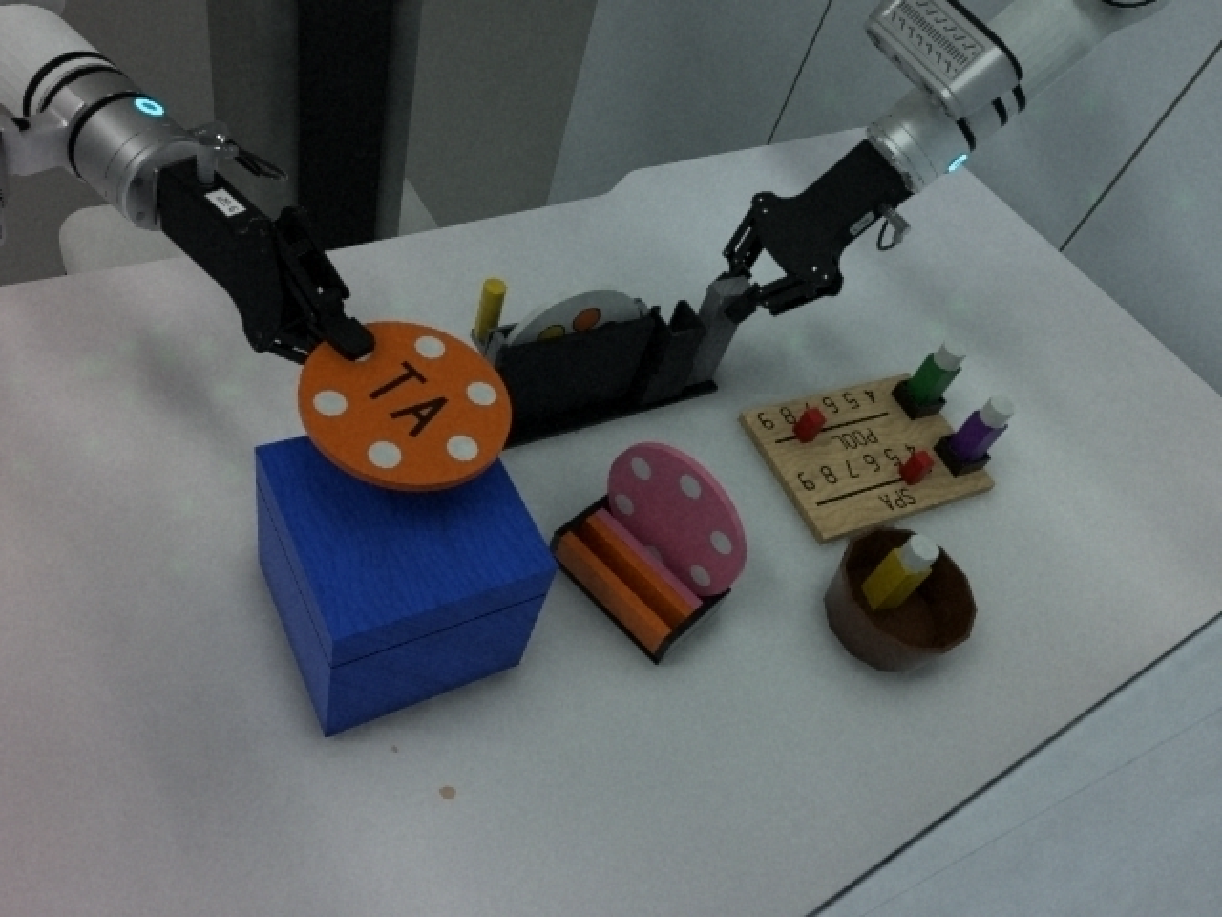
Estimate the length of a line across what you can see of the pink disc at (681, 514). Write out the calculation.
Real span: about 10.2 cm
Opposite edges: (620, 453), (740, 573)
Span in pixels = sqrt((740 - 620)^2 + (573 - 453)^2) = 170 px
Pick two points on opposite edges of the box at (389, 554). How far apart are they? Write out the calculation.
Real span: about 15.1 cm
Opposite edges: (273, 599), (524, 503)
Span in pixels = sqrt((524 - 273)^2 + (599 - 503)^2) = 269 px
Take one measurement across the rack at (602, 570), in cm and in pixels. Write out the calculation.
Real span: about 10.3 cm
Opposite edges: (578, 514), (696, 630)
Span in pixels = sqrt((696 - 578)^2 + (630 - 514)^2) = 165 px
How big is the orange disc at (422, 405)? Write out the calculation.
Real span: about 10.3 cm
Opposite edges: (297, 405), (509, 405)
Span in pixels = 509 - 297 = 212 px
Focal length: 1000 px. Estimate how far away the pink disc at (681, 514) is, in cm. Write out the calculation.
Distance from the camera = focal length * real span / span in pixels = 1000 * 10.2 / 170 = 60.0 cm
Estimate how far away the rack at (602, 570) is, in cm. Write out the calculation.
Distance from the camera = focal length * real span / span in pixels = 1000 * 10.3 / 165 = 62.4 cm
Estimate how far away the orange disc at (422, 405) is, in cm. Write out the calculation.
Distance from the camera = focal length * real span / span in pixels = 1000 * 10.3 / 212 = 48.6 cm
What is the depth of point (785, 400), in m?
0.783
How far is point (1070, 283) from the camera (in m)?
0.989
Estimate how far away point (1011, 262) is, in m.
0.985
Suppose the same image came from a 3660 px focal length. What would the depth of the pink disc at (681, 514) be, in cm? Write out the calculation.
Distance from the camera = focal length * real span / span in pixels = 3660 * 10.2 / 170 = 219.6 cm
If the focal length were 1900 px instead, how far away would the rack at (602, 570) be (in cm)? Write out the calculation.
Distance from the camera = focal length * real span / span in pixels = 1900 * 10.3 / 165 = 118.6 cm
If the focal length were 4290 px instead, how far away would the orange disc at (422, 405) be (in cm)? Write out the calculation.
Distance from the camera = focal length * real span / span in pixels = 4290 * 10.3 / 212 = 208.4 cm
